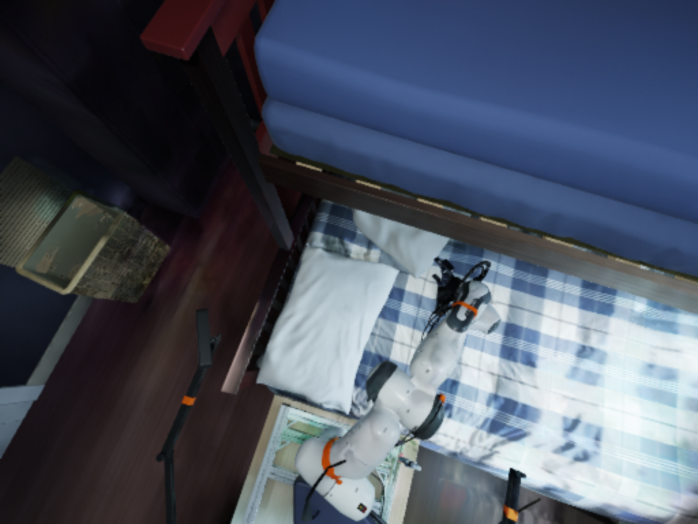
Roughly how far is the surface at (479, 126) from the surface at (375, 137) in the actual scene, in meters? ~0.19 metres
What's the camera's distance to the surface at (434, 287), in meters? ~1.49 metres
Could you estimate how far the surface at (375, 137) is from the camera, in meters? ~0.64 metres
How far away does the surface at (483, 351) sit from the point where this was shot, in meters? ~1.44 metres
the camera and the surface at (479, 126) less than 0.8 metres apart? yes
